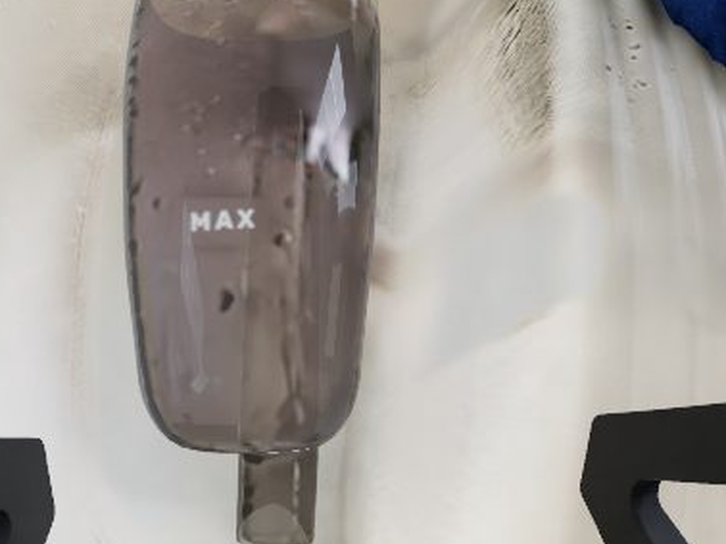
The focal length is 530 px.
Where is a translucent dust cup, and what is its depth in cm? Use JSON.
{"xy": [260, 137], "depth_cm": 17.9}
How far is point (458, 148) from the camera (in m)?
0.237
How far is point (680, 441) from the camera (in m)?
0.054
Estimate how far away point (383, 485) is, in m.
0.228
